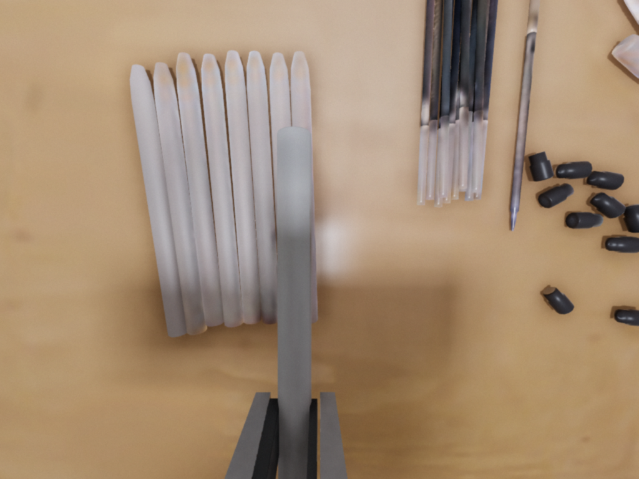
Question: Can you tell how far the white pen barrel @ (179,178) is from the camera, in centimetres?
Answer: approx. 12.9 cm

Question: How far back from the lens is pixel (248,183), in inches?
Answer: approx. 5.1 in

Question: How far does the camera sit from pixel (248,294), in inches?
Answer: approx. 5.3 in

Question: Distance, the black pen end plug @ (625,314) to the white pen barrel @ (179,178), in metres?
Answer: approx. 0.225 m

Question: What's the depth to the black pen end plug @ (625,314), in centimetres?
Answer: approx. 14.1 cm

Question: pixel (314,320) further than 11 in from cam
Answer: no

